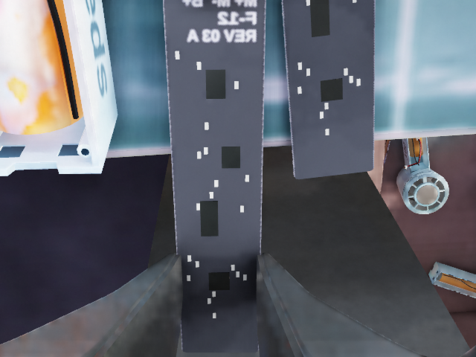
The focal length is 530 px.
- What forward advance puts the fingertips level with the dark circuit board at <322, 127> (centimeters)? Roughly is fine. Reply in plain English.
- Ignoring sideways offset, the dark circuit board at <322, 127> is ahead of the fingertips along the approach axis by 2 cm.
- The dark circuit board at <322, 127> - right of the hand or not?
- yes
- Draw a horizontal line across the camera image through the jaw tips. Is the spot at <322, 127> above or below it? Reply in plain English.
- The spot at <322, 127> appears above the jaw tips in the camera image.
